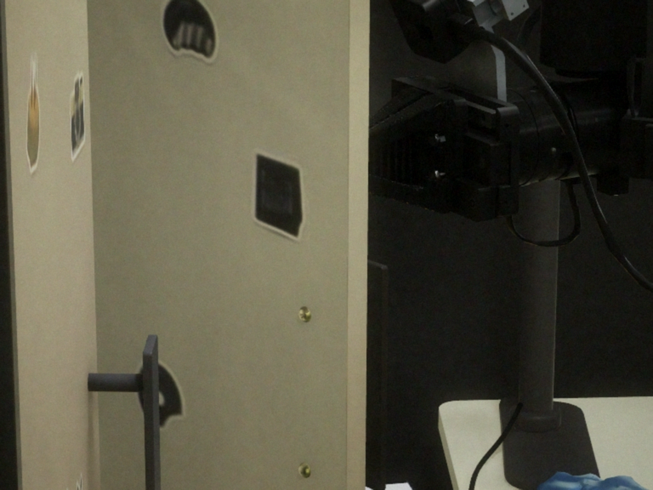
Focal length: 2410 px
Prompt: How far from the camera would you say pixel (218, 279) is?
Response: It's about 1.44 m away.

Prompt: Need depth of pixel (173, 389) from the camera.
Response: Depth: 1.50 m.

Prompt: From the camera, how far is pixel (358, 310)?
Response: Estimated at 1.36 m.

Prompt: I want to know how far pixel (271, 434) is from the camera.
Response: The depth is 1.43 m.

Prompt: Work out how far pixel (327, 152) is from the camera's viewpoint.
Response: Close to 1.34 m.

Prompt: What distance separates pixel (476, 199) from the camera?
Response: About 1.38 m from the camera.

